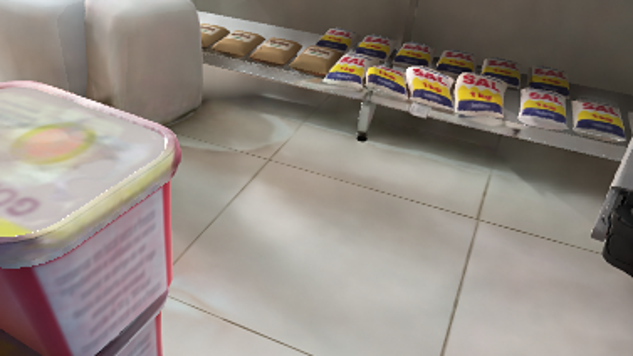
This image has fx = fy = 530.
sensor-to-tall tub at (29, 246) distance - 6in
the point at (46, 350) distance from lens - 8in
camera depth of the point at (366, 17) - 77in
